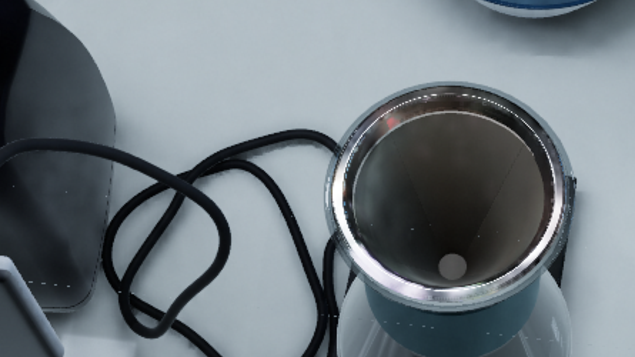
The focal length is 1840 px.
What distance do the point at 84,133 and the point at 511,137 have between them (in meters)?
0.283

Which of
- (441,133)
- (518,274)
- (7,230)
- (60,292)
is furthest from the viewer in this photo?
(60,292)

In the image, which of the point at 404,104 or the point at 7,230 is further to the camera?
the point at 7,230

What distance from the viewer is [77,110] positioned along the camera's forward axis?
1017 mm

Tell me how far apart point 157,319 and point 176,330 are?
0.013 m

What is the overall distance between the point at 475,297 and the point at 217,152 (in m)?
0.329

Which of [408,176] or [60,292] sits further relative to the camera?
[60,292]

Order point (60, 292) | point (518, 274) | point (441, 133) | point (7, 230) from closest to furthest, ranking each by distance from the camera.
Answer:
point (518, 274), point (441, 133), point (7, 230), point (60, 292)

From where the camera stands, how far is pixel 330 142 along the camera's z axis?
43.64 inches

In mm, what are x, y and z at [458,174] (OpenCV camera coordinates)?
(68, -2, 887)

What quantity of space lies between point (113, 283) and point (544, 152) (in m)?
0.339

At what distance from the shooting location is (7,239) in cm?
97.6

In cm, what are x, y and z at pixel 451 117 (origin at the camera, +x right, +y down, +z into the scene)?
(6.3, -2.9, 86.5)

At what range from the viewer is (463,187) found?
0.892 metres

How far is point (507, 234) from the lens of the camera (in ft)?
2.874

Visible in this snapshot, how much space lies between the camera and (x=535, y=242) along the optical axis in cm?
82.6

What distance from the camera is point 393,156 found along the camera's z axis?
86.9 centimetres

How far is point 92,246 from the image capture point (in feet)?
3.494

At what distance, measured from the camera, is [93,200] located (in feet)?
3.479

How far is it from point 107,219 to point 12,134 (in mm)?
211

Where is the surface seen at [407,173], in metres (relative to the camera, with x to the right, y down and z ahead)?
(0.043, -0.002, 0.880)

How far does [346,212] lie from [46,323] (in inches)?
5.66
